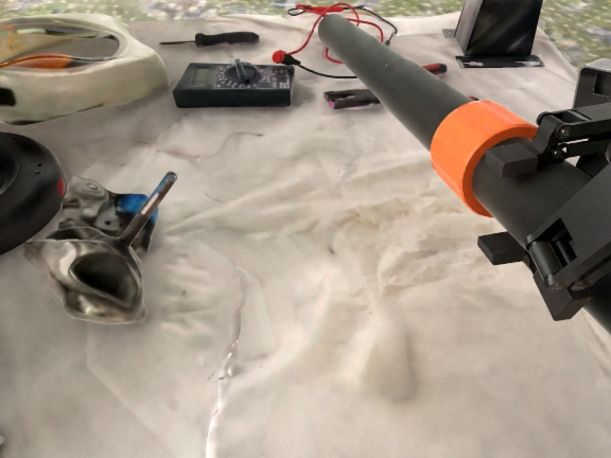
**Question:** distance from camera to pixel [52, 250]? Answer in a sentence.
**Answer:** In camera coordinates, pixel [52, 250] has a depth of 33.3 centimetres.

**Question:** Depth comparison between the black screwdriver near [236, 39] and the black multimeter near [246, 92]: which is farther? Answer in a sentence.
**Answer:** Between the black multimeter near [246, 92] and the black screwdriver near [236, 39], the one that lies farther from the camera is the black screwdriver.

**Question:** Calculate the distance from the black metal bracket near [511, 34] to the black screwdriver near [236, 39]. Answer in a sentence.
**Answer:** The distance separating the black metal bracket near [511, 34] and the black screwdriver near [236, 39] is roughly 36.4 centimetres.

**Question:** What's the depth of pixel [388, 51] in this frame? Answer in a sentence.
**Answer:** The range from the camera to pixel [388, 51] is 45.9 centimetres.

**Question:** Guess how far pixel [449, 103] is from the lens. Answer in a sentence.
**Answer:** Seen from the camera, pixel [449, 103] lies at a depth of 32.4 centimetres.

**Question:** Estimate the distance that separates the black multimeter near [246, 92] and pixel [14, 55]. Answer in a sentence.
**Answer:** The vector from the black multimeter near [246, 92] to pixel [14, 55] has a length of 34.7 centimetres.

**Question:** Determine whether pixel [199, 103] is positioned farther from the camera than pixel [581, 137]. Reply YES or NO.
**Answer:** YES

